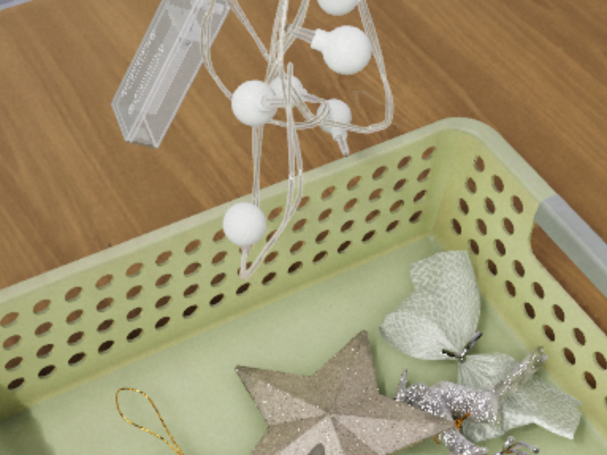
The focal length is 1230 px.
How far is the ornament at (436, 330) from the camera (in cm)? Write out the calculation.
Physical size ≈ 4.5 cm
Opposite edges: (398, 349), (480, 310)
Size in the image = sqrt((480 - 398)^2 + (349 - 310)^2) = 91 px
Distance = focal length * physical size / size in the image = 1230 * 4.5 / 91 = 60.8 cm
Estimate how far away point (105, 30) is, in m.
0.78
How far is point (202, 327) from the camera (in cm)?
60.8
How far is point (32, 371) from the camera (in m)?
0.56
